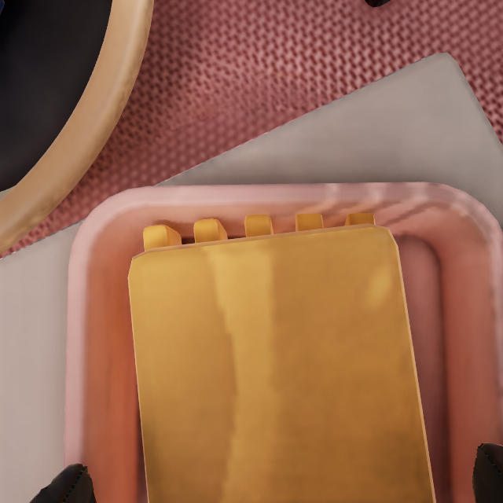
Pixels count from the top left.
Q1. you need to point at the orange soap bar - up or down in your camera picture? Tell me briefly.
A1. Up from the camera's view.

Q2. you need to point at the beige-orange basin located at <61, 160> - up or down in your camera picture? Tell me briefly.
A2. Up from the camera's view.

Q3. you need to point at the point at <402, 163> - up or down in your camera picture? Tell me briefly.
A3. Up from the camera's view.

